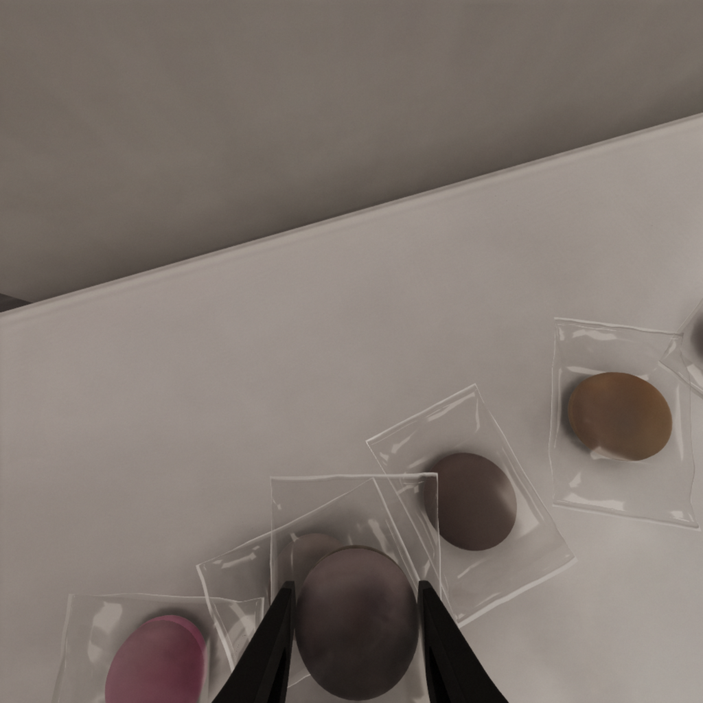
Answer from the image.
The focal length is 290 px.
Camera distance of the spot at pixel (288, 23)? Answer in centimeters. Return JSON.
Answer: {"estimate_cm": 8.4}
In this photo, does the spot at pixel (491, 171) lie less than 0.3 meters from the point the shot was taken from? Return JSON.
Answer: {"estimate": true}
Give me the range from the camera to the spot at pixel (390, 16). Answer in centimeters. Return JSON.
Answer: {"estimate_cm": 8.9}
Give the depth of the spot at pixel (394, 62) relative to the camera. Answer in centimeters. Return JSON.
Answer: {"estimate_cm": 10.1}
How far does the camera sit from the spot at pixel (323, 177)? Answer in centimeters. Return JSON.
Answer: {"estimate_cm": 14.1}
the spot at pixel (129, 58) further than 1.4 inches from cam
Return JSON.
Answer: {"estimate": true}
